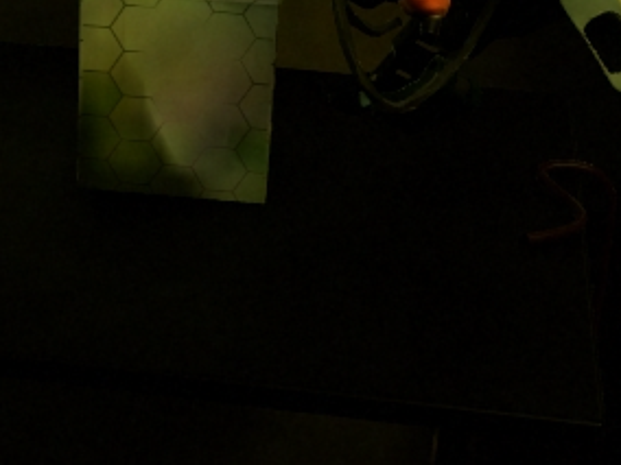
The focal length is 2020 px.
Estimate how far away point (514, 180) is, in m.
1.21
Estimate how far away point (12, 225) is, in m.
1.15
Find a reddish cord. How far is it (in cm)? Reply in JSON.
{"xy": [543, 236], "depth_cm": 113.3}
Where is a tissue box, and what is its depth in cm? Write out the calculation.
Pixel: (147, 42)
Endpoints: (78, 53), (275, 76)
Apparent size = sqrt((275 - 78)^2 + (76 - 53)^2) = 198 px
True size ≈ 11.2 cm
Distance from the camera = focal length * true size / apparent size = 2020 * 11.2 / 198 = 114.3 cm
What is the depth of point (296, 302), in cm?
108.0
